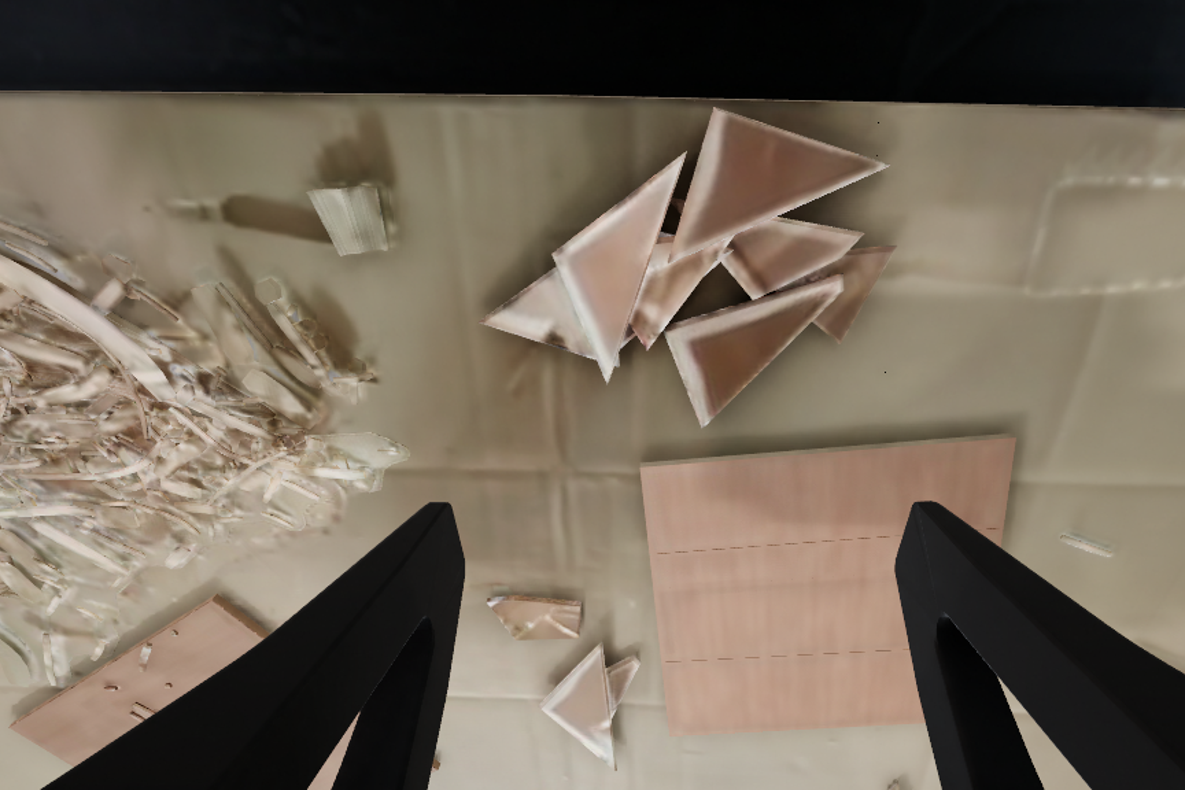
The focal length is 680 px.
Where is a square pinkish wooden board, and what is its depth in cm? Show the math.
Pixel: (715, 512)
Edges: (644, 508), (1010, 480)
Size in pixels = sqrt((1010 - 644)**2 + (508 - 480)**2) = 367 px
Actual size ~ 12.0 cm
Depth = focal length * actual size / size in pixels = 680 * 12.0 / 367 = 22.2 cm
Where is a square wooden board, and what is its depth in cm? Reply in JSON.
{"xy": [702, 701], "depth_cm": 27.7}
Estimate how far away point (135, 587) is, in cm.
25.8
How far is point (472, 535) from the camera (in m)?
0.24
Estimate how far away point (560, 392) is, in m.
0.21
